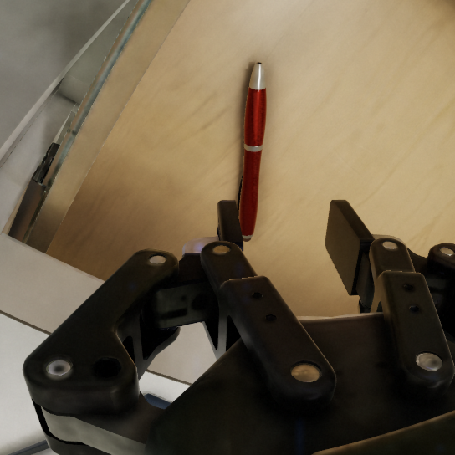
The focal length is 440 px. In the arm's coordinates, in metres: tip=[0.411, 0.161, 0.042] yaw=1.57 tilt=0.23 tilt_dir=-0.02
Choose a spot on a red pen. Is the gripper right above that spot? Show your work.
Red pen: at (260, 106)
Going straight down, the gripper lands at: (255, 109)
Error right in the picture ≈ 0.003 m
Error up in the picture ≈ 0.002 m
Picture right, in the arm's axes = (cos(yaw), sin(yaw)) = (cos(1.57), sin(1.57)) = (0.001, 1.000)
Picture up, in the arm's axes = (-sin(yaw), cos(yaw)) = (-1.000, 0.001)
Move = error right * picture right + error up * picture up = 0.003 * (0.001, 1.000) + 0.002 * (-1.000, 0.001) = (-0.002, 0.003) m
Goal = tip + move = (0.411, 0.161) + (-0.002, 0.003) = (0.409, 0.164) m
Distance to move = sqrt((-0.002)^2 + 0.003^2) = 0.004 m
Lined up (within 0.02 m)? 0.004 < 0.02, so yes
